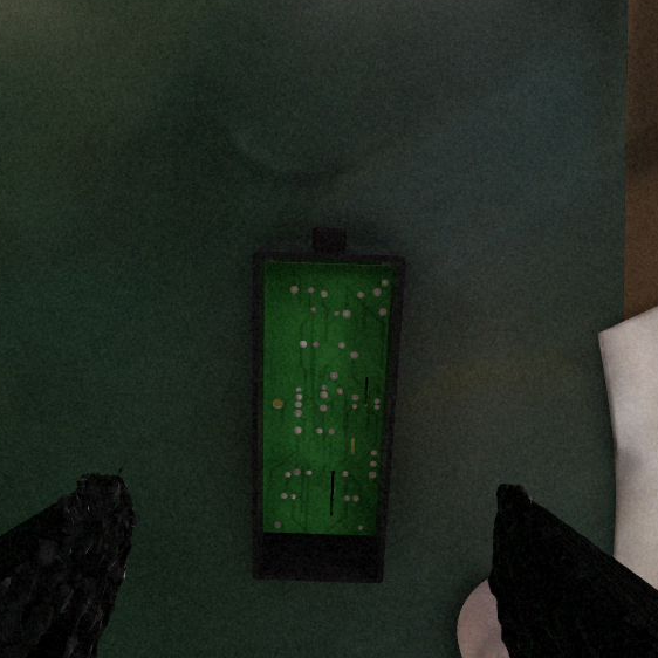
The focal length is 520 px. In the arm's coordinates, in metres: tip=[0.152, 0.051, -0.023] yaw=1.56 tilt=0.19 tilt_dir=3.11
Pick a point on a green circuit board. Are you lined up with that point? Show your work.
Green circuit board: at (320, 319)
Spot straight below the gripper: (315, 387)
Error right in the picture: about 0.001 m
Error up in the picture: about 0.021 m
Picture right, in the arm's axes = (cos(yaw), sin(yaw)) = (cos(1.56), sin(1.56)) = (0.011, 1.000)
Picture up, in the arm's axes = (-sin(yaw), cos(yaw)) = (-1.000, 0.011)
Move = error right * picture right + error up * picture up = 0.001 * (0.011, 1.000) + 0.021 * (-1.000, 0.011) = (-0.021, 0.001) m
New position = tip + move = (0.152, 0.051) + (-0.021, 0.001) = (0.131, 0.052) m
Distance to move = sqrt((-0.021)^2 + 0.001^2) = 0.021 m
Lined up (within 0.02 m)? 0.021 >= 0.02, so no
